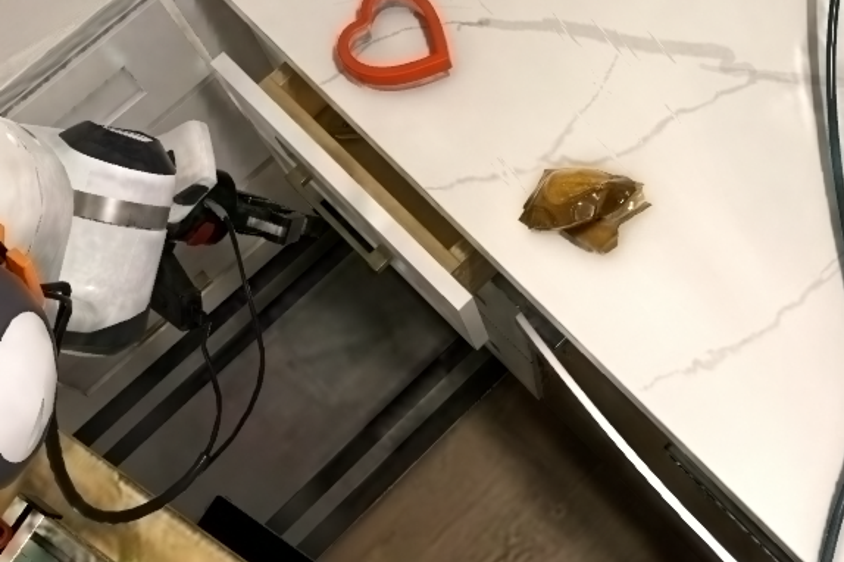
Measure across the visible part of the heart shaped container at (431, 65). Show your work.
True size ≈ 9.6 cm
Edge pixels: (338, 50), (440, 25)
Apparent size = sqrt((440 - 338)^2 + (50 - 25)^2) = 105 px
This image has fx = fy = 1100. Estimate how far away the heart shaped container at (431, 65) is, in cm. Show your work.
Distance = focal length * true size / apparent size = 1100 * 9.6 / 105 = 100.6 cm
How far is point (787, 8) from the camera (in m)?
1.017
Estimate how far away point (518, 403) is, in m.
1.813
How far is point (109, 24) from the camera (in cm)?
111.2
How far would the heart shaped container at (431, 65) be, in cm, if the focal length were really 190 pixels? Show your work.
Distance = focal length * true size / apparent size = 190 * 9.6 / 105 = 17.4 cm
